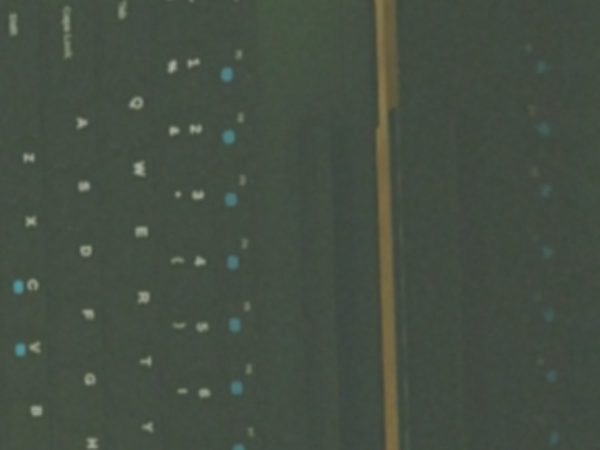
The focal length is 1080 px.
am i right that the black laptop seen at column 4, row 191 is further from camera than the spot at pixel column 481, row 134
Yes.
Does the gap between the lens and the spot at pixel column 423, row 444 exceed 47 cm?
No.
